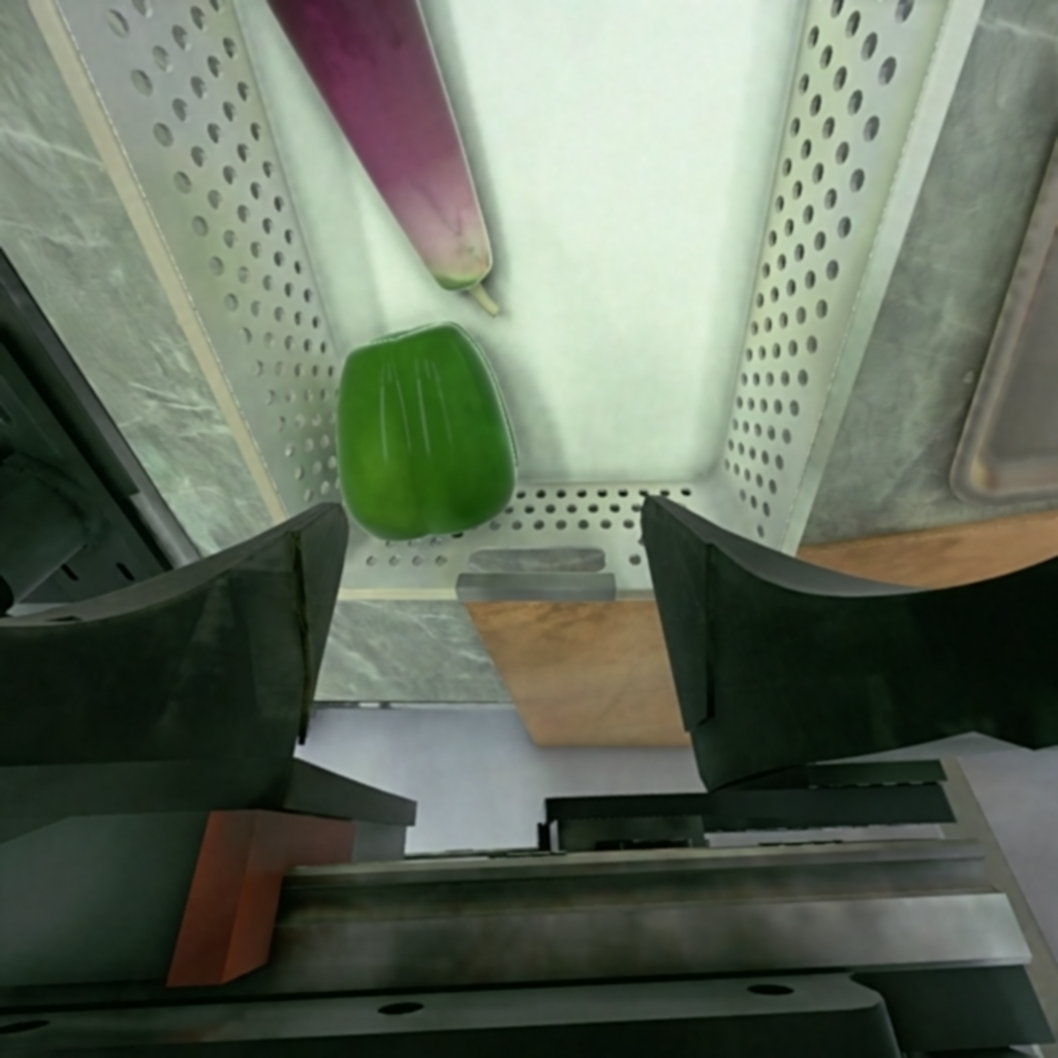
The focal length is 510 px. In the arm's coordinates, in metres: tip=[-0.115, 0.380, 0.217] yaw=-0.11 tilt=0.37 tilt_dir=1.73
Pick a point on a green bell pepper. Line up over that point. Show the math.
Green bell pepper: pixel (428, 409)
Spot straight below the gripper: (523, 344)
Error right in the picture ≈ -0.032 m
Error up in the picture ≈ -0.005 m
Picture right, in the arm's axes = (cos(yaw), sin(yaw)) = (cos(-0.11), sin(-0.11)) = (0.994, -0.110)
Picture up, in the arm's axes = (-sin(yaw), cos(yaw)) = (0.110, 0.994)
Move = error right × picture right + error up × picture up = -0.032 × (0.994, -0.110) + (-0.005) × (0.110, 0.994) = (-0.032, -0.001) m
New position = tip + move = (-0.115, 0.380) + (-0.032, -0.001) = (-0.147, 0.379) m
Length of the move = √((-0.032)² + (-0.001)²) = 0.032 m
Lined up before the move (within 0.02 m)? 0.032 ≥ 0.02, so no
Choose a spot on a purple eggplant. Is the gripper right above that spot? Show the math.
Purple eggplant: pixel (371, 100)
Spot straight below the gripper: (523, 344)
Error right in the picture ≈ -0.044 m
Error up in the picture ≈ 0.086 m
Picture right, in the arm's axes = (cos(yaw), sin(yaw)) = (cos(-0.11), sin(-0.11)) = (0.994, -0.110)
Picture up, in the arm's axes = (-sin(yaw), cos(yaw)) = (0.110, 0.994)
Move = error right × picture right + error up × picture up = -0.044 × (0.994, -0.110) + 0.086 × (0.110, 0.994) = (-0.034, 0.090) m
New position = tip + move = (-0.115, 0.380) + (-0.034, 0.090) = (-0.149, 0.470) m
Length of the move = √((-0.034)² + 0.090²) = 0.096 m
Lined up (within 0.02 m)? 0.096 ≥ 0.02, so no
